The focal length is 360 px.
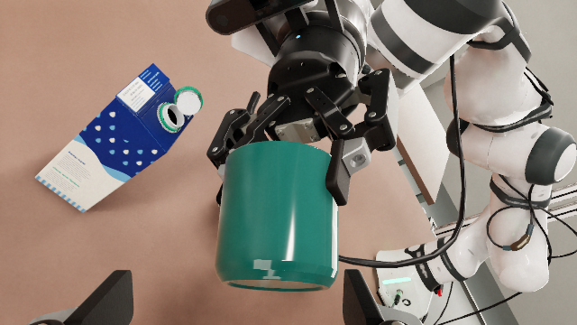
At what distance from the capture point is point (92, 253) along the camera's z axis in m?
0.46

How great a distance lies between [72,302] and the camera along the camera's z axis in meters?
0.42

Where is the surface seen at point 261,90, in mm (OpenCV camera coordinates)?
(-73, -189, 953)

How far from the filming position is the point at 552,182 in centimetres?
61.1

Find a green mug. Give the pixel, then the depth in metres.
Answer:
[275, 225], 0.181 metres

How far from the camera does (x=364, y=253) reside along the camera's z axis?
1024mm

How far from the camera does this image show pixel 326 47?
0.28 meters

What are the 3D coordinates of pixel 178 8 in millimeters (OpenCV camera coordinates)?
(-249, -350, 820)

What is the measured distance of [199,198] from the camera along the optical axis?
63.3 centimetres

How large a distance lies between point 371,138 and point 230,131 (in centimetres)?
12.0

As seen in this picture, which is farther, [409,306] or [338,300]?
[409,306]

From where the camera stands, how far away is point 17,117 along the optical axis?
45.4 centimetres

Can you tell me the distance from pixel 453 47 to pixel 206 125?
489 mm

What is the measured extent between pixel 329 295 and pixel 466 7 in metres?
0.65

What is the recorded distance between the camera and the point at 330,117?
23.8 centimetres

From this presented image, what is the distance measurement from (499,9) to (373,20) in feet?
0.40

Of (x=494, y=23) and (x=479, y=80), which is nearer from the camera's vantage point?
(x=494, y=23)

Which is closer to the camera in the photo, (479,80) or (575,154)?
(479,80)
